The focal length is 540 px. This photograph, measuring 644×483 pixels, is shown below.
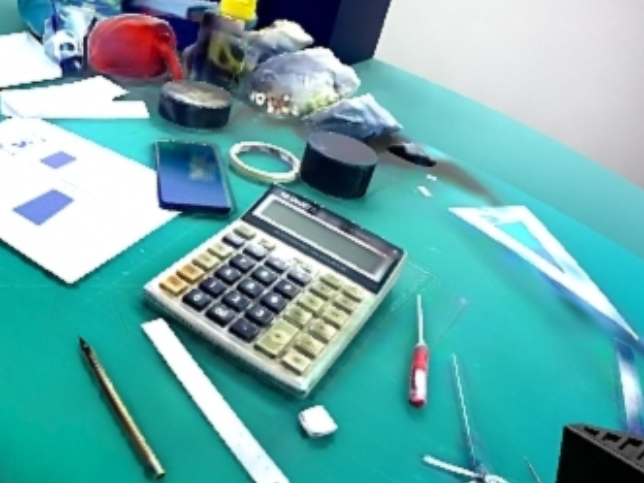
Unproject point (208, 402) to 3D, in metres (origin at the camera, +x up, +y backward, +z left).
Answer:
(-0.110, -0.353, 0.077)

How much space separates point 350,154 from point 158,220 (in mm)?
260

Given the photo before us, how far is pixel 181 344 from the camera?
389 mm

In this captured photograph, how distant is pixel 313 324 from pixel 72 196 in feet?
0.924

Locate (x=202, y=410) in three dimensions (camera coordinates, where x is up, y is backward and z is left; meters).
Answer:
(-0.114, -0.346, 0.079)

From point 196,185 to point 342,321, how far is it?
241 millimetres

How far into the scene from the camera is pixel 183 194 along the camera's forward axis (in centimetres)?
54.9

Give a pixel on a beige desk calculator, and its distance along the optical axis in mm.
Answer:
[260, 270], 459 mm

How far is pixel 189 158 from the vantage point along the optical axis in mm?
622

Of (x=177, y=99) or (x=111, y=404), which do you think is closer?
(x=111, y=404)

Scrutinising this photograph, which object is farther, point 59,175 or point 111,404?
point 59,175

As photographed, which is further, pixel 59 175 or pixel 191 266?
pixel 59 175

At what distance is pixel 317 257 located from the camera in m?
0.498

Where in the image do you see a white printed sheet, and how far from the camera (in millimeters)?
(68, 177), 532 millimeters

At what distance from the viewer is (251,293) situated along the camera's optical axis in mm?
434

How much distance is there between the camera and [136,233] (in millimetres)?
486

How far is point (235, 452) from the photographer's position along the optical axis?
0.326 meters

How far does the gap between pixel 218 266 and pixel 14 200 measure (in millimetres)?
222

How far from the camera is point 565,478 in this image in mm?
89

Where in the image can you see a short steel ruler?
(241,439)
